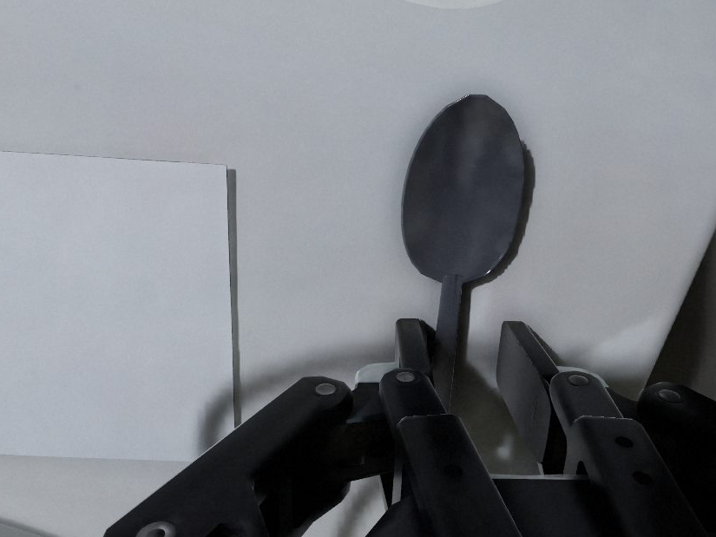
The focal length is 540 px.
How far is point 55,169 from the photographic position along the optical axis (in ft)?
0.49

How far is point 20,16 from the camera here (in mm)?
143

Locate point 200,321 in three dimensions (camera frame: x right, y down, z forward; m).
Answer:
(-0.048, 0.016, 0.164)

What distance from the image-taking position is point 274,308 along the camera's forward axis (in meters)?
0.17

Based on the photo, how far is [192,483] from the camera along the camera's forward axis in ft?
0.28

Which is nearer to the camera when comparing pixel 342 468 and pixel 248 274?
pixel 342 468

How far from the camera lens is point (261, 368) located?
17.2cm

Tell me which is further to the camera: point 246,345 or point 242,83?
point 246,345

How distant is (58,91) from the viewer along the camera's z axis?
14.8 centimetres

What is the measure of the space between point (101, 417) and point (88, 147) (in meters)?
0.09

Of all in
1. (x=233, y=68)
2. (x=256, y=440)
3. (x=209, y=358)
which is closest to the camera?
(x=256, y=440)

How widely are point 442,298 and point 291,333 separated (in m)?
0.05

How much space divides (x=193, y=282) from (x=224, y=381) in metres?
0.03

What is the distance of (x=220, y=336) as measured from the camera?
0.544 feet

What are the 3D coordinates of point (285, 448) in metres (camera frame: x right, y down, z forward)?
(-0.013, 0.033, 0.098)

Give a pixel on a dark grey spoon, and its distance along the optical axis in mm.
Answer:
[482,139], 141 mm

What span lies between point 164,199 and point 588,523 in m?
0.13

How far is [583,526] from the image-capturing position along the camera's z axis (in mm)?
82
